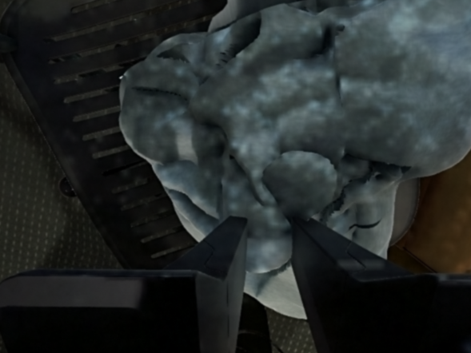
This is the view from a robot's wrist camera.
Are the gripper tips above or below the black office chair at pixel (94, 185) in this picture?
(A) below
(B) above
A

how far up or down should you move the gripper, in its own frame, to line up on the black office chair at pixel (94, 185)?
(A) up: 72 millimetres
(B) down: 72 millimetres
B

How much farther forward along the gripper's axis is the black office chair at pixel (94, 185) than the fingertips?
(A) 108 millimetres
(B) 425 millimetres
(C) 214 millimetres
C

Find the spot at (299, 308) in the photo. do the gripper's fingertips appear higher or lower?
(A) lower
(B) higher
B

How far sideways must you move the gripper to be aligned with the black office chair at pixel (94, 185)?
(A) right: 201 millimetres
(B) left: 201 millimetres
B

